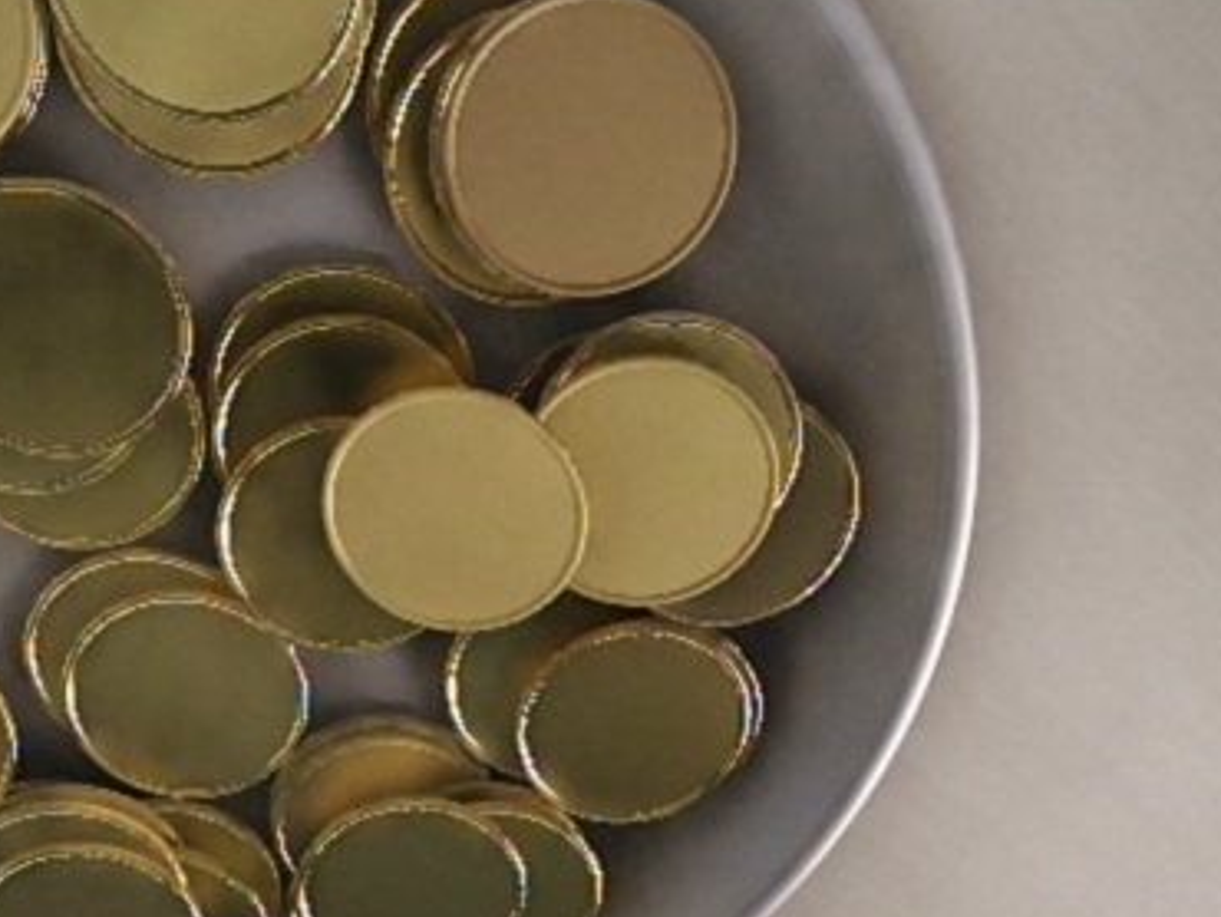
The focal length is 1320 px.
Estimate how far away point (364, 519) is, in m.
0.168
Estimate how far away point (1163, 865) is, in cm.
22.3
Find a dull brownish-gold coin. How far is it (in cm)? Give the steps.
Location: (556, 186)
Edge pixels: (443, 141), (735, 141)
Apparent span = 735 - 443 = 292 px
Actual span ≈ 3.3 cm
Depth = focal length × actual span / apparent span = 1320 × 3.3 / 292 = 14.9 cm
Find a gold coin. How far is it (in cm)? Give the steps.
Location: (447, 509)
Edge pixels: (320, 507), (587, 507)
Apparent span = 587 - 320 = 267 px
Actual span ≈ 3.4 cm
Depth = focal length × actual span / apparent span = 1320 × 3.4 / 267 = 16.8 cm
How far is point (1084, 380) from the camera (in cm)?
18.0
